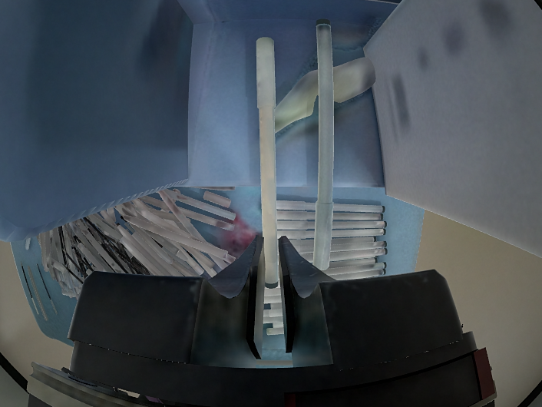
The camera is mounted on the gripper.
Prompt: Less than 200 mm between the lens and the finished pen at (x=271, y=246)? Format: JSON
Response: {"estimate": true}

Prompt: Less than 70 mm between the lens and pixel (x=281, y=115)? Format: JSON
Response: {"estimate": false}

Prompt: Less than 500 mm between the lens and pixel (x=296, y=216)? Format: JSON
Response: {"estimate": true}

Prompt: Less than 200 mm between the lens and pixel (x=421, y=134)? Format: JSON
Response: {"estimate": true}

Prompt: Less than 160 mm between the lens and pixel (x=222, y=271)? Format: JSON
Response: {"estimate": true}

